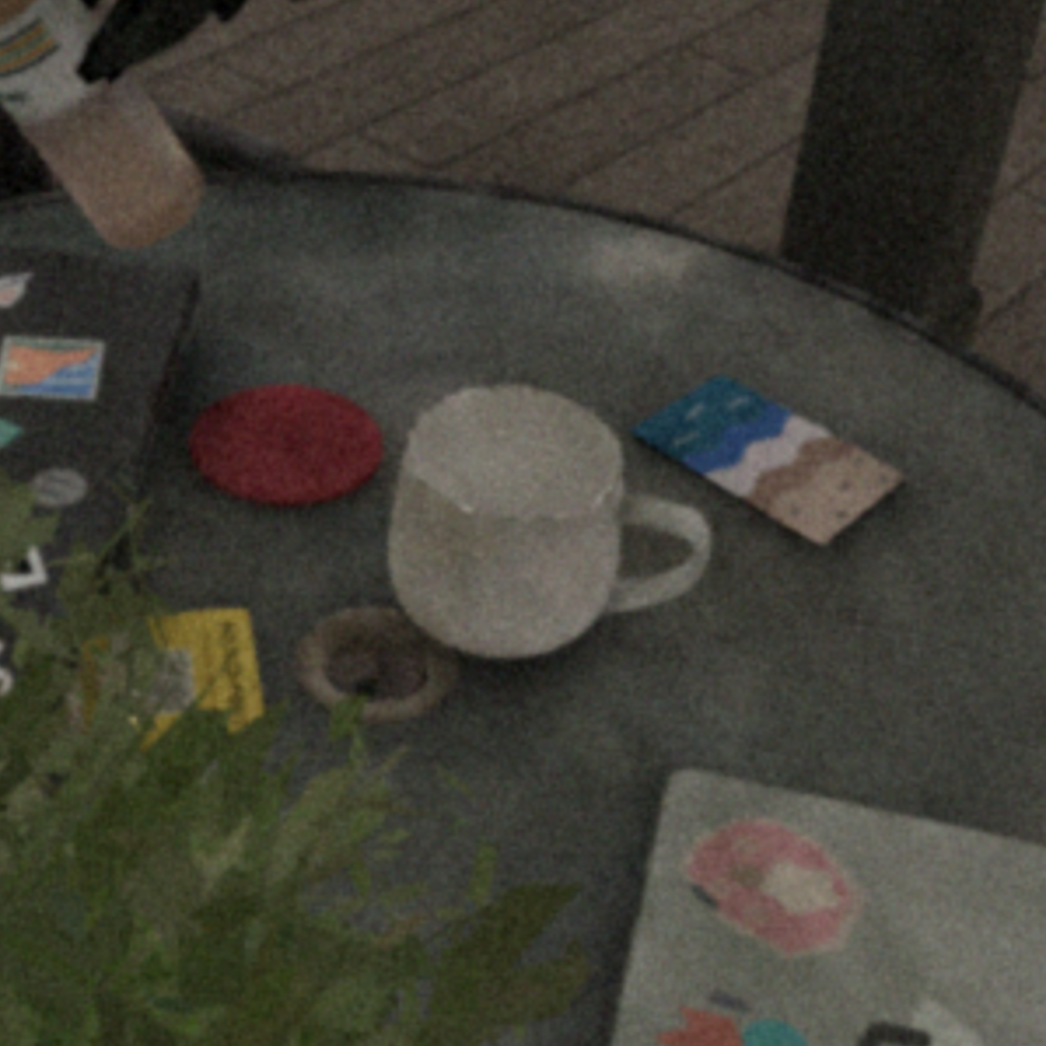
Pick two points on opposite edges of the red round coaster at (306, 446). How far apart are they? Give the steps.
Actual span ≈ 8.9 cm
Edges: (189, 446), (384, 446)
Span in pixels = 384 − 189 = 195 px
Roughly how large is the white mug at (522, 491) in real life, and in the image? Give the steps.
Actual span ≈ 11.1 cm
Edges: (477, 388), (584, 631)
Span in pixels = √((584 − 477)² + (631 − 388)²) = 266 px
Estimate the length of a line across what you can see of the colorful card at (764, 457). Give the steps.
Actual span ≈ 11.2 cm
Edges: (670, 405), (865, 513)
Span in pixels = √((865 − 670)² + (513 − 405)²) = 223 px
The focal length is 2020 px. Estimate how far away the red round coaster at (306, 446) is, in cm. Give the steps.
Distance = focal length × actual span ÷ span in pixels = 2020 × 8.9 ÷ 195 = 92.2 cm
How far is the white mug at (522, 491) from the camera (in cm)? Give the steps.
Distance = focal length × actual span ÷ span in pixels = 2020 × 11.1 ÷ 266 = 84.3 cm
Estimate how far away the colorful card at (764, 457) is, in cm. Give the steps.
Distance = focal length × actual span ÷ span in pixels = 2020 × 11.2 ÷ 223 = 101.5 cm
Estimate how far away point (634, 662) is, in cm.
85.0
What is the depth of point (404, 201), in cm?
111.8
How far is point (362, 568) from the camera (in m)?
0.88
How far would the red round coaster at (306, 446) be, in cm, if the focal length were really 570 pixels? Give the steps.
Distance = focal length × actual span ÷ span in pixels = 570 × 8.9 ÷ 195 = 26.0 cm
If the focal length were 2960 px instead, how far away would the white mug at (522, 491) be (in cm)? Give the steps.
Distance = focal length × actual span ÷ span in pixels = 2960 × 11.1 ÷ 266 = 123.5 cm
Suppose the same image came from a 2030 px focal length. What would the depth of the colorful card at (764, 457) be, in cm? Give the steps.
Distance = focal length × actual span ÷ span in pixels = 2030 × 11.2 ÷ 223 = 102.0 cm
